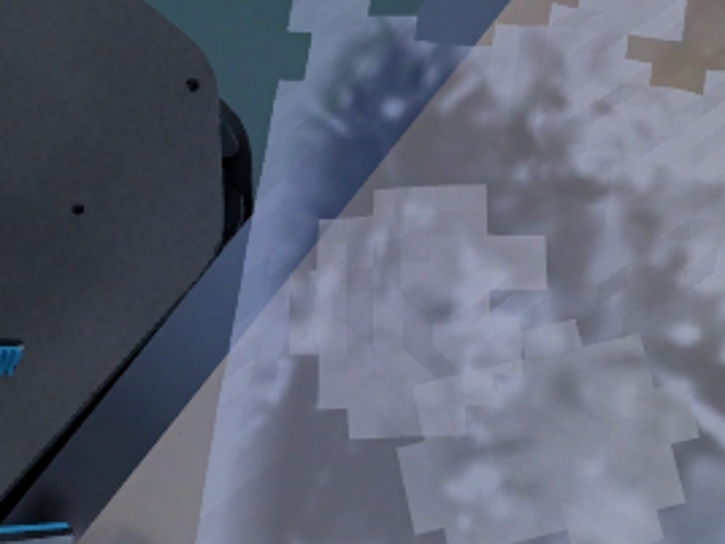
Query: Distance from camera to the spot at (133,196): does it exceed 0.54 m?
A. Yes B. No
Result: A.
Query: Report the depth value at the spot at (101,185).
A. 0.6 m B. 1.2 m
Result: B.
Query: How far into the scene is the spot at (190,44), counting from the camera?
A. 1.2 m B. 0.8 m
Result: A.
Query: At what distance from the camera does the spot at (36,142) appear?
A. 0.8 m B. 1.2 m
Result: B.
Query: More than 0.53 m between the camera and the spot at (112,307)?
A. Yes B. No
Result: A.
Query: Find the distance between the spot at (36,142) and the spot at (133,196).
A. 0.1 m B. 0.7 m C. 0.3 m D. 0.2 m
Result: A.
Query: depth of the spot at (123,334)
A. 0.6 m B. 0.4 m C. 0.8 m D. 1.2 m
Result: D.
Query: From where this photo was taken, how far away is the spot at (136,112)?
A. 6.0 m B. 2.7 m C. 1.2 m D. 0.6 m
Result: C.
